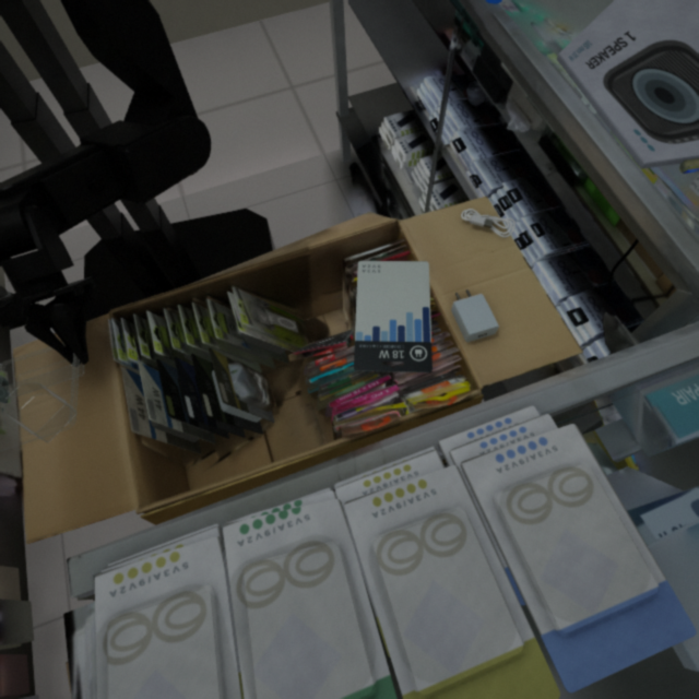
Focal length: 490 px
> What's the minimum gripper opening that fits around the flat white package at pixel (545, 537)?
A) 57.2cm
B) 12.0cm
C) 26.2cm
D) 5.5cm
B) 12.0cm
> Please tell me whether the flat white package at pixel (545, 537) or the box at pixel (564, 230) is farther from the camera.
A) the flat white package
B) the box
B) the box
